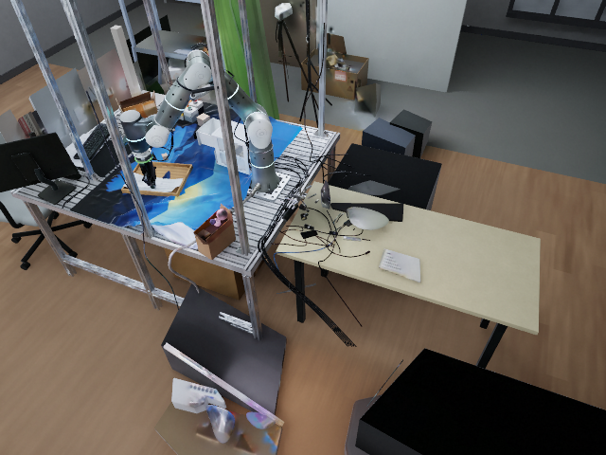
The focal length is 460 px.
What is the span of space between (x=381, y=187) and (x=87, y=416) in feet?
6.643

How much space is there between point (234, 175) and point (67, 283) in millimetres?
1850

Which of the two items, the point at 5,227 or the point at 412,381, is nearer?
the point at 412,381

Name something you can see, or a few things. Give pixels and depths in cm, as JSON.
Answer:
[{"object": "wooden tray", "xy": [161, 169], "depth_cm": 265.9}, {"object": "carton", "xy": [214, 242], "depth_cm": 212.9}, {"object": "monitor", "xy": [29, 153], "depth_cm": 236.2}, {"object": "white rectangular slab", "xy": [404, 269], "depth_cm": 213.5}]

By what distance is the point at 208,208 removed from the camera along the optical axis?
95.51 inches

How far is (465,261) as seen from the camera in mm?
2174

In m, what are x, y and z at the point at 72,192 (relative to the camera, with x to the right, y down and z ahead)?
(-1.272, -0.191, 2.544)

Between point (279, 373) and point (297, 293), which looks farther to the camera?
point (279, 373)

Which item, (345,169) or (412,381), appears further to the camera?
(345,169)

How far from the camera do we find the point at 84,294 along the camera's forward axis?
298.6 centimetres

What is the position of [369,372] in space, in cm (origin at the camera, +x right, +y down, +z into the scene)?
(37.1, 80.3, 256.3)

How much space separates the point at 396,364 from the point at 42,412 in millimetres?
1925

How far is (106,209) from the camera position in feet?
7.999

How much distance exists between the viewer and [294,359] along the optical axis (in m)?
2.626

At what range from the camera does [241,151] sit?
9.025 ft

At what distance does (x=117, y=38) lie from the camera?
2884 mm

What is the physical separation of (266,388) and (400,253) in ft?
3.294

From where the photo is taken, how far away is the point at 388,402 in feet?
6.503
